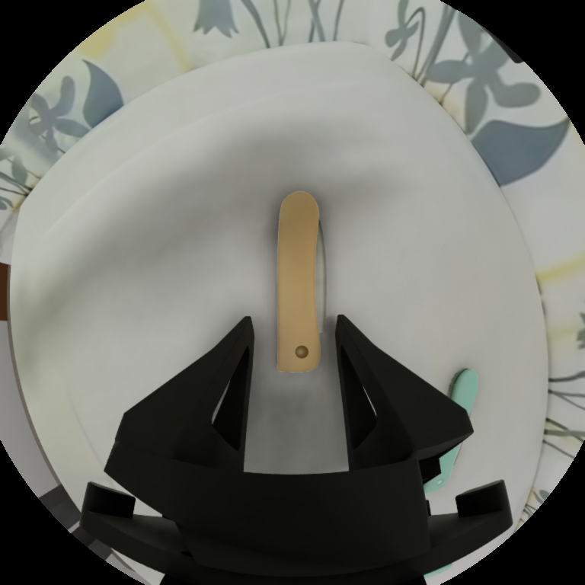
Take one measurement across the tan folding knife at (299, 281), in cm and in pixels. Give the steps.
Physical span ≈ 2.6 cm
Edge pixels: (277, 281), (326, 282)
Span in pixels = √((326 - 277)² + (282 - 281)²) = 49 px
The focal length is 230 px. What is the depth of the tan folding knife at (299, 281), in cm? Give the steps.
Distance = focal length · physical span / span in pixels = 230 · 2.6 / 49 = 12.2 cm
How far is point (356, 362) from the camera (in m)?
0.075
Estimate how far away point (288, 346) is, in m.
0.112
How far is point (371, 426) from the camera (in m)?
0.081
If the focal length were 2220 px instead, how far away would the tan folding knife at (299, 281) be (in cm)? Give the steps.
Distance = focal length · physical span / span in pixels = 2220 · 2.6 / 49 = 117.8 cm
